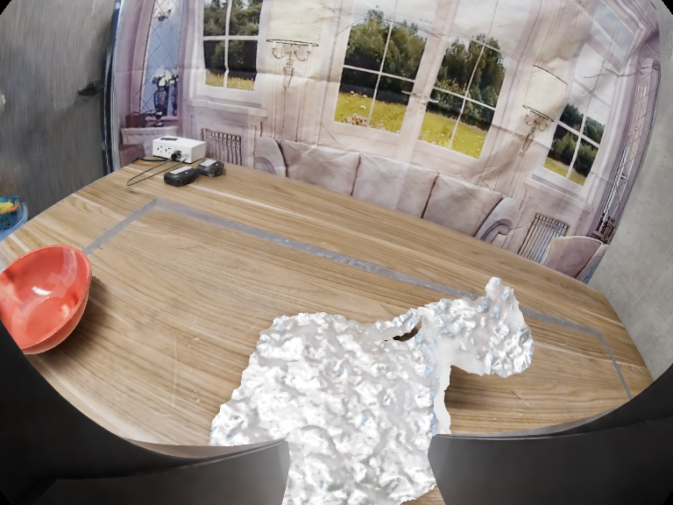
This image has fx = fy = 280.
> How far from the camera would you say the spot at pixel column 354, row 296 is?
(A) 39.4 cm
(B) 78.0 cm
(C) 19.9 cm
(A)
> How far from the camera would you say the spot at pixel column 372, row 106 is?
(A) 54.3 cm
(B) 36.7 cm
(A)
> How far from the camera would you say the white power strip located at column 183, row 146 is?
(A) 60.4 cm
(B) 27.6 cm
(A)
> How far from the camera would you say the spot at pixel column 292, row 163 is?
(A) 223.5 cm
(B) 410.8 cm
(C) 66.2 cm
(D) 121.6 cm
(C)
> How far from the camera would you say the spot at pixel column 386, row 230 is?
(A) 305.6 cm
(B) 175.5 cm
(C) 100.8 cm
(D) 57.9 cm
(D)
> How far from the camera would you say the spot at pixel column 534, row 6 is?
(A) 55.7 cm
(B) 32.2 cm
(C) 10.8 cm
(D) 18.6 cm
(B)
